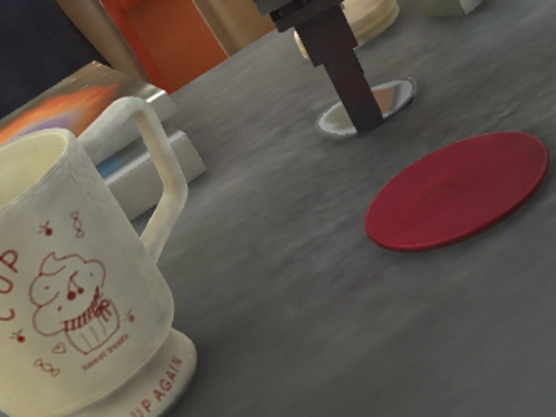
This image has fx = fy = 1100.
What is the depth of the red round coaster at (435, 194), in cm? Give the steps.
True size ≈ 8.6 cm
Opposite edges: (368, 237), (547, 147)
Size in the image = √((547 − 368)² + (237 − 147)²) = 200 px
Depth = focal length × true size / size in the image = 1100 × 8.6 / 200 = 47.3 cm
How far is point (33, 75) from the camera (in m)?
1.224
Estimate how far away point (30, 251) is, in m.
0.400
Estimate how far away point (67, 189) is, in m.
0.408
